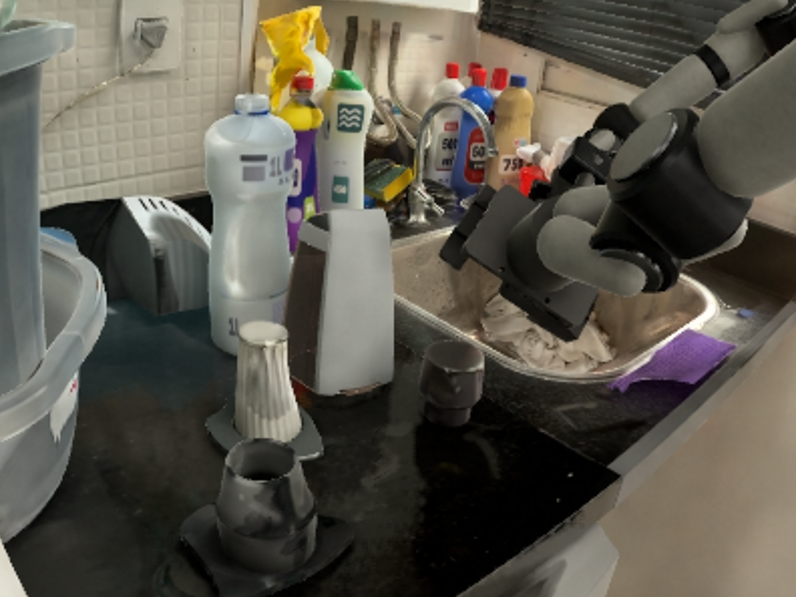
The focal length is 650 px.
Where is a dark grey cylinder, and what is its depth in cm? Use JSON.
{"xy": [449, 405], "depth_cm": 54.1}
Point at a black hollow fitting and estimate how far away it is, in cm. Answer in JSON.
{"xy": [252, 545], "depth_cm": 35.5}
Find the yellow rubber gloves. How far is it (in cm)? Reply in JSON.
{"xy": [288, 63], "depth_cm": 80.1}
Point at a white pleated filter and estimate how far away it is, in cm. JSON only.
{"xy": [258, 364], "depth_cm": 47.5}
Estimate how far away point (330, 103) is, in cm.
84.9
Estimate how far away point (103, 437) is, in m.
0.469
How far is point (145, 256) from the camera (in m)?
0.613
